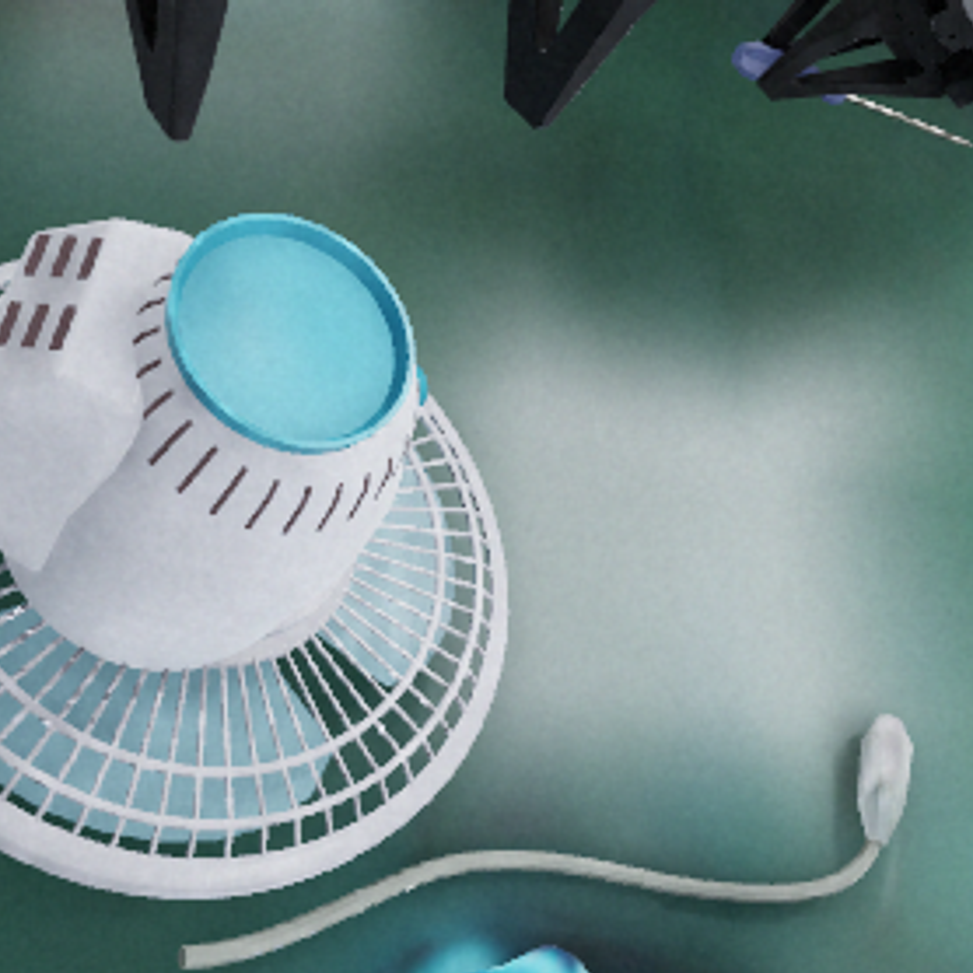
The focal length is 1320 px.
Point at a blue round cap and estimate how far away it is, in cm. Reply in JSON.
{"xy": [250, 351], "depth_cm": 29.3}
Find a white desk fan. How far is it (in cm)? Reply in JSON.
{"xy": [162, 558], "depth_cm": 31.4}
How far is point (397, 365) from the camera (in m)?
0.309
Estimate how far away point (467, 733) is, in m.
0.424
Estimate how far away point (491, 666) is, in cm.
43.9
